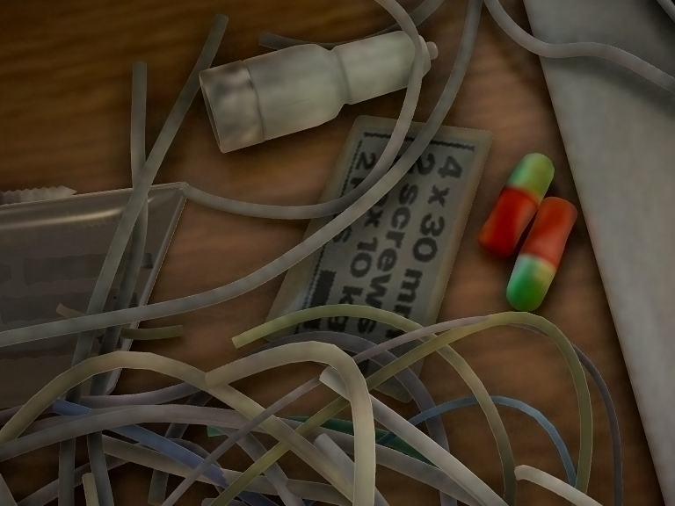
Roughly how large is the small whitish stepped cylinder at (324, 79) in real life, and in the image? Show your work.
Physical span ≈ 5.7 cm
Endpoints: (208, 113), (414, 54)
Apparent span = √((414 − 208)² + (113 − 54)²) = 214 px
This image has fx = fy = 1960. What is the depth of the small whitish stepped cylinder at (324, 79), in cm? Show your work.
Depth = focal length × physical span / apparent span = 1960 × 5.7 / 214 = 52.2 cm
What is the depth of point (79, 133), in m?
0.528
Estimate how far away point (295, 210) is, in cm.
51.1
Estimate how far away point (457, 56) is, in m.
0.527
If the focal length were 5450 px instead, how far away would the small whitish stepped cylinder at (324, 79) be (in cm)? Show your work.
Depth = focal length × physical span / apparent span = 5450 × 5.7 / 214 = 145.2 cm
